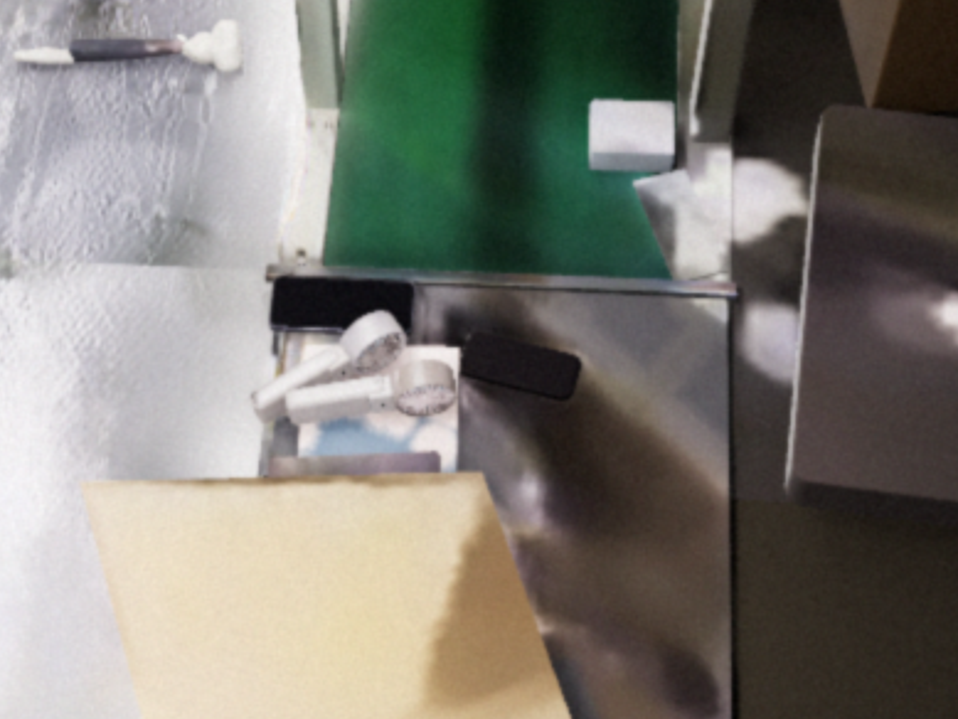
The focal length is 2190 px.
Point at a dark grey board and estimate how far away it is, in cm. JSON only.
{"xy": [589, 506], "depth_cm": 226.2}
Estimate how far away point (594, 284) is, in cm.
240.8
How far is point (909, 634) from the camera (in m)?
2.202
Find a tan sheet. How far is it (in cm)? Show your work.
Pixel: (336, 663)
Edges: (126, 657), (546, 647)
Span in pixels = √((546 − 126)² + (657 − 647)²) = 420 px
Physical span ≈ 40.4 cm
Depth = focal length × physical span / span in pixels = 2190 × 40.4 / 420 = 210.7 cm
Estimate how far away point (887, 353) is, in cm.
231.0
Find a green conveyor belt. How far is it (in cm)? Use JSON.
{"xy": [533, 13], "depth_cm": 262.0}
